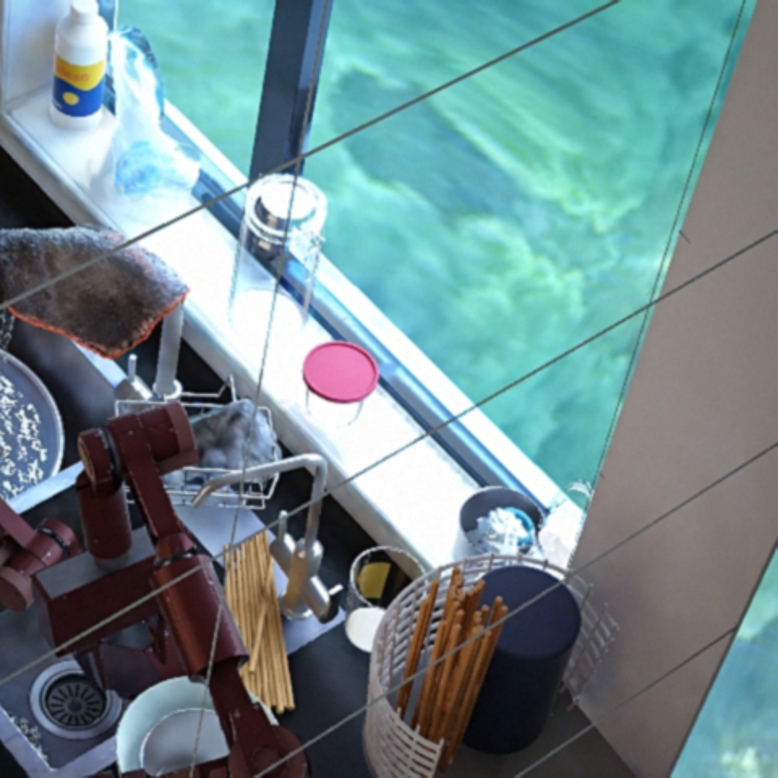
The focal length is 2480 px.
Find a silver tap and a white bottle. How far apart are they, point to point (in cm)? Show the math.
Silver tap: pixel (307, 594), depth ≈ 280.0 cm
White bottle: pixel (75, 104), depth ≈ 314.9 cm
Gap in the image plane ≈ 65.9 cm
Depth gap = 314.9 − 280.0 = 34.9 cm
Total distance = √(gap in the image plane² + depth gap²) = √(65.9² + 34.9²) = 74.6 cm
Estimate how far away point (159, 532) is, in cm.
230.8
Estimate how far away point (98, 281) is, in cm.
273.8
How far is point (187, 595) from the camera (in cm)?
227.0
